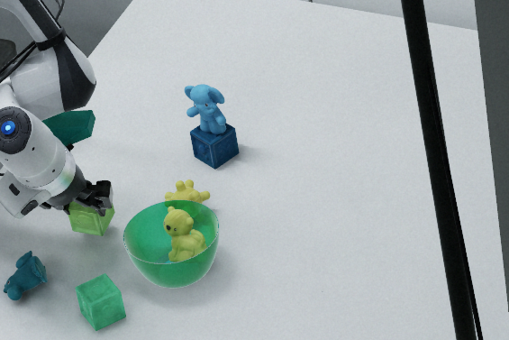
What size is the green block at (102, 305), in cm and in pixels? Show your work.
Physical span ≈ 7.6 cm
Opposite edges: (90, 279), (111, 324)
Apparent span = √((111 - 90)² + (324 - 279)²) = 50 px
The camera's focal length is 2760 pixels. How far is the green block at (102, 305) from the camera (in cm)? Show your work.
Distance = focal length · physical span / apparent span = 2760 · 7.6 / 50 = 419.5 cm
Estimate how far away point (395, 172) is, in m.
4.407
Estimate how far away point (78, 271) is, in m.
4.357
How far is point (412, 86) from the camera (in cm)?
457.5
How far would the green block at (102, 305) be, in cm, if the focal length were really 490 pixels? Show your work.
Distance = focal length · physical span / apparent span = 490 · 7.6 / 50 = 74.5 cm
